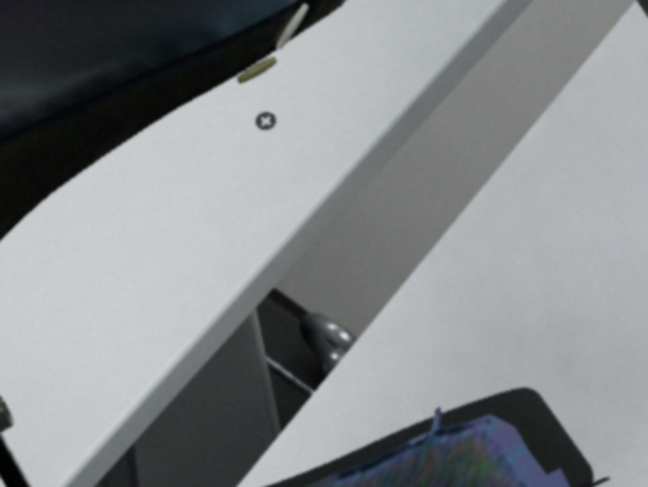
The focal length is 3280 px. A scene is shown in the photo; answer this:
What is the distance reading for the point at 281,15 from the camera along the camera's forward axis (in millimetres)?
381

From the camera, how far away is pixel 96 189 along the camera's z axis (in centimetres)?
79.3

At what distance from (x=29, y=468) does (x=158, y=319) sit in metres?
0.05

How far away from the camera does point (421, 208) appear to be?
5.312ft

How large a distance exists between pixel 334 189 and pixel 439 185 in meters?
0.84

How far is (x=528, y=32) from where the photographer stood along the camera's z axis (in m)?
1.66

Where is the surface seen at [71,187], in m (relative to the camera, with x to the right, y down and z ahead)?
(-0.061, -0.014, 0.794)

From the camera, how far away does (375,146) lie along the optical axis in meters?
0.80

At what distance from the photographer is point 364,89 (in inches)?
31.51

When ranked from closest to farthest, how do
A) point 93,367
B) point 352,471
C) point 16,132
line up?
1. point 16,132
2. point 352,471
3. point 93,367

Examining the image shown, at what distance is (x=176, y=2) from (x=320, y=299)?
1219 mm

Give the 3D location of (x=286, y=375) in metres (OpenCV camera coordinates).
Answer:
(-0.016, 0.058, 1.449)

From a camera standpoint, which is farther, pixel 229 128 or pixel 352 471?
pixel 229 128

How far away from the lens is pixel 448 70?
0.81 meters

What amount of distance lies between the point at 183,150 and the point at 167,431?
44.9 centimetres

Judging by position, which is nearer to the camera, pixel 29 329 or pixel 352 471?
pixel 352 471

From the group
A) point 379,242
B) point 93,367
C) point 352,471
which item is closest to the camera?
point 352,471

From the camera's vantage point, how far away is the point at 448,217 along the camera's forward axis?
1.62m

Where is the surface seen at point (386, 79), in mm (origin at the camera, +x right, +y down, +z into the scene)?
(15, -40, 801)

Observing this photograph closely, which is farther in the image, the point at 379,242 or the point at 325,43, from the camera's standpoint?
the point at 379,242

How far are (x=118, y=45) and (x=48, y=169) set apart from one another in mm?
17

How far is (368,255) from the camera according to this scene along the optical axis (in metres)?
1.61

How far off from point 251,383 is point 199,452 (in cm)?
3.3
